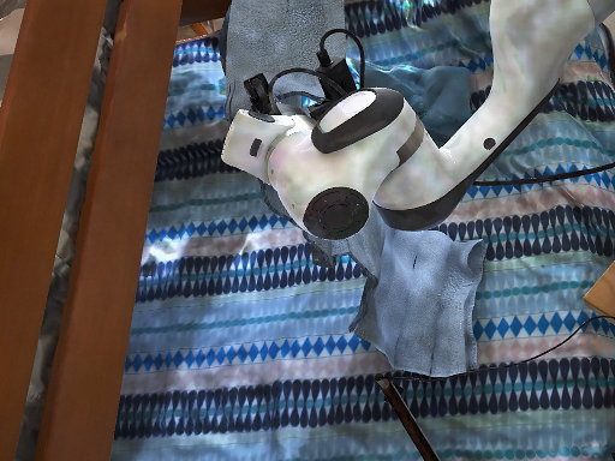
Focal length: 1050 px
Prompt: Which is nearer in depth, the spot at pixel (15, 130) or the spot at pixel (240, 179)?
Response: spot at pixel (15, 130)

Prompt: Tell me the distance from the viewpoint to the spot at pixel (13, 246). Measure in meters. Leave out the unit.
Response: 1.20

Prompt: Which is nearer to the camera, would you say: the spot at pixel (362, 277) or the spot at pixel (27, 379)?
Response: spot at pixel (27, 379)

